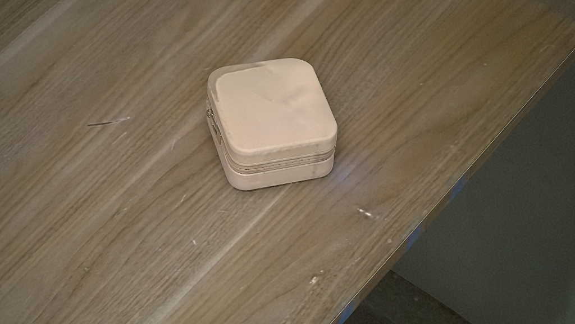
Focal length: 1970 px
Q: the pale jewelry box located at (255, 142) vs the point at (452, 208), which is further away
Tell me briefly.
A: The point at (452, 208), I'd say.
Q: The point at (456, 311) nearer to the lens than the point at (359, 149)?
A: No
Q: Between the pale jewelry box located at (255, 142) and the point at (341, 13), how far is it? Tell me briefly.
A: Straight line: 0.23 meters.
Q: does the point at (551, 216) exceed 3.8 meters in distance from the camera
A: No
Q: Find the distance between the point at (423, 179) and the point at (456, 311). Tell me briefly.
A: Best guess: 0.97 meters.
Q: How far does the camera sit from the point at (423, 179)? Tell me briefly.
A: Its depth is about 1.70 meters.
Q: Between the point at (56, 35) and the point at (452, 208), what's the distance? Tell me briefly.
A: Just about 0.86 meters.
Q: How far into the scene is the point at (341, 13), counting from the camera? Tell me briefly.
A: 1.82 meters.
